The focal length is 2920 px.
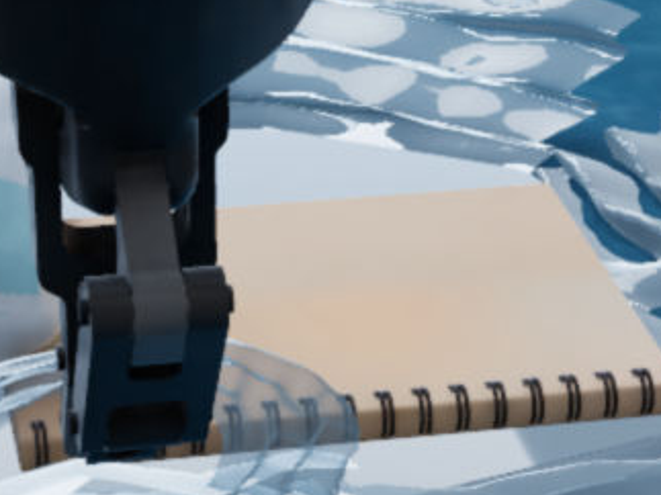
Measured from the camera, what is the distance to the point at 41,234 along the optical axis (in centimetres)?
54.4

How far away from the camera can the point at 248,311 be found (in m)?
0.874

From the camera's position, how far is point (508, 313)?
87.4cm

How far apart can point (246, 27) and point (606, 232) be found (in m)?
0.478

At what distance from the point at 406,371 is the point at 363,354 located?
1.6cm

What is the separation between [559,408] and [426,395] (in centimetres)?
3.9

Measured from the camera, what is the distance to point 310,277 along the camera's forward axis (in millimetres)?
896

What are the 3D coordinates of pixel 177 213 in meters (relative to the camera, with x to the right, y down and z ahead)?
(-0.029, -0.006, 0.559)

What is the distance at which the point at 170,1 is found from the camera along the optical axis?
1.567ft

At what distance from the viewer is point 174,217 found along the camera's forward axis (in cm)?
55.9

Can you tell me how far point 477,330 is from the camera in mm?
864

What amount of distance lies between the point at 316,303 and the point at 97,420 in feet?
1.134

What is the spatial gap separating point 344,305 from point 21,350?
0.349 feet

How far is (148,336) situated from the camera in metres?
0.507

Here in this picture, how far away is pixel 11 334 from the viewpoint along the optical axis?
817 millimetres

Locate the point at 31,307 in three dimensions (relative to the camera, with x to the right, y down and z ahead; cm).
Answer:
(-8.3, 1.7, 81.2)

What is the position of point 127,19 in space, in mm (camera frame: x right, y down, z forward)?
(-33, -38, 480)
